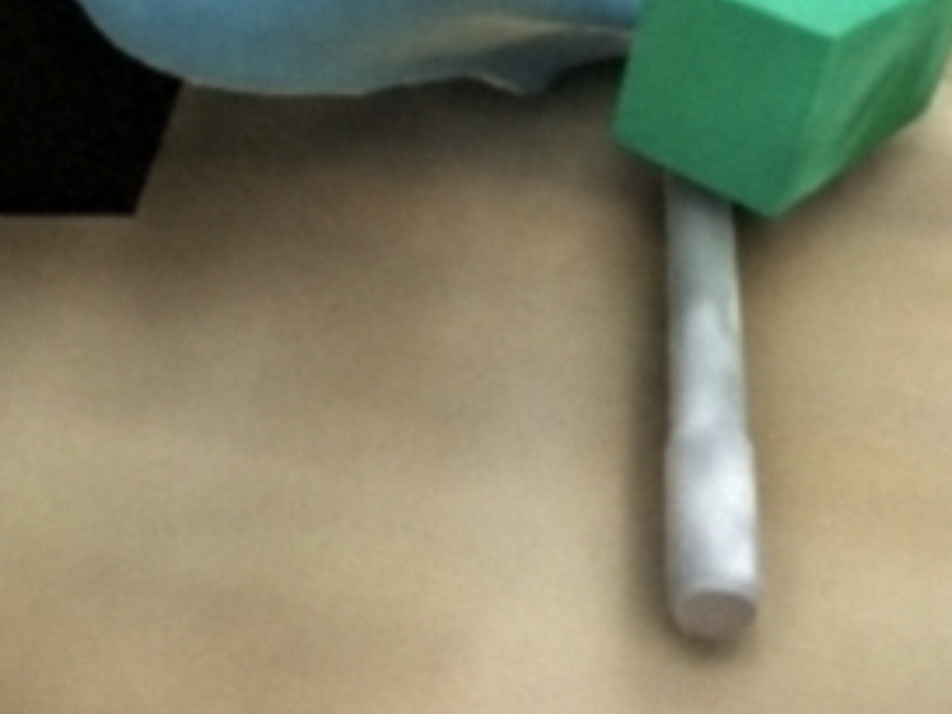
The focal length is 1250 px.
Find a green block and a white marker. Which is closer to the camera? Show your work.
Green block: pixel (785, 103), depth ≈ 21.8 cm
White marker: pixel (712, 474), depth ≈ 19.5 cm
Comparison: 19.5 < 21.8
Closer: white marker
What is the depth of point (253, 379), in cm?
23.5
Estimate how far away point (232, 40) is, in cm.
21.0
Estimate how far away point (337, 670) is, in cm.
19.3
